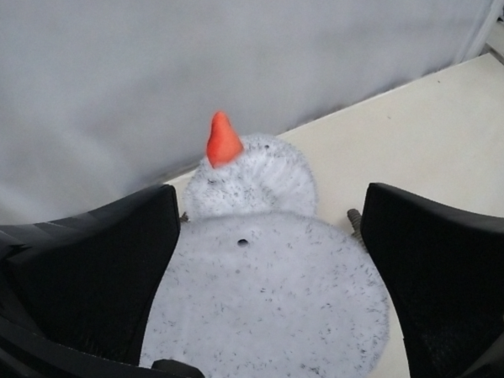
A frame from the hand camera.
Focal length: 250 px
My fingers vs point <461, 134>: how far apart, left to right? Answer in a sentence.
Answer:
With respect to the gripper tips, the lateral displacement of point <461, 134> is 30.5 cm to the right.
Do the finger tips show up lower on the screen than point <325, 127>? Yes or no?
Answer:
Yes.
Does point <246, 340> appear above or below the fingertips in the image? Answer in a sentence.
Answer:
In the image, point <246, 340> is below the fingertips.
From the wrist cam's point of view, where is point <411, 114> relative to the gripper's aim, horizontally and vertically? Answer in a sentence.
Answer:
Lining up the fingers on point <411, 114> means moving them 21.7 cm to the right and 1.4 cm up.
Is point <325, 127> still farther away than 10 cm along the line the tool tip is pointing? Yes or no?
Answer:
yes
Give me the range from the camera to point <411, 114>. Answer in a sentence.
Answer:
The range from the camera to point <411, 114> is 31.1 cm.
